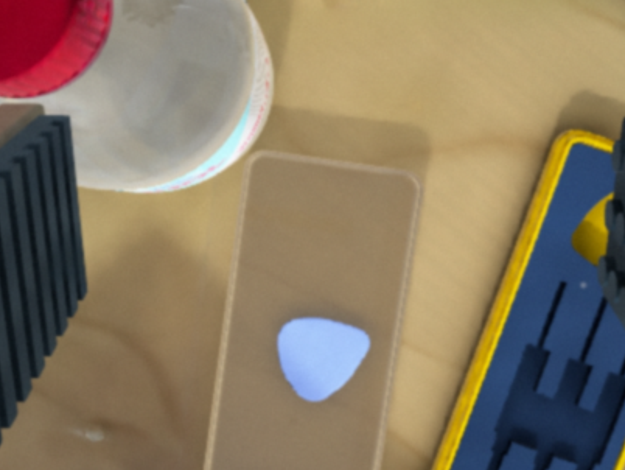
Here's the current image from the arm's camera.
The dark blue tray seen at <576, 410> has a depth from the camera of 34 cm.
Pixel <58, 234> lies at roughly 9 cm from the camera.
The distance from the camera to the light blue pick seen at <335, 352> is 34 cm.
The distance of pixel <478, 140> from the light blue pick seen at <335, 352> is about 9 cm.
